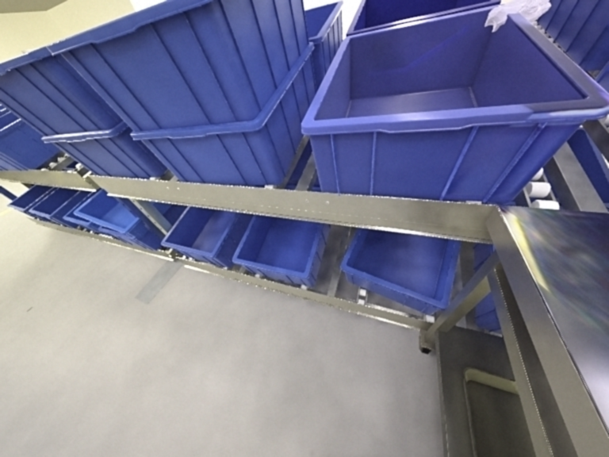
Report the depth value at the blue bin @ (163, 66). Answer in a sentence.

Looking through the camera, the blue bin @ (163, 66) is about 13.5 inches away.

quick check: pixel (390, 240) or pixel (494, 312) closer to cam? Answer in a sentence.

Of pixel (390, 240) and pixel (494, 312), nearest the camera position is pixel (494, 312).

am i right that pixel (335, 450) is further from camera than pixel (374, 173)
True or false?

true

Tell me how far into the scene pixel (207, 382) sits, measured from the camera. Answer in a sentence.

Relative to the camera, pixel (207, 382) sits at a depth of 34.4 inches.

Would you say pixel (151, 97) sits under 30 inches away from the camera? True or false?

true

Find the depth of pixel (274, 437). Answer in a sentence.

Pixel (274, 437) lies at roughly 28.4 inches from the camera.

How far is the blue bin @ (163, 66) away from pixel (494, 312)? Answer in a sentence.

The real-world distance between the blue bin @ (163, 66) and pixel (494, 312) is approximately 40.3 inches.

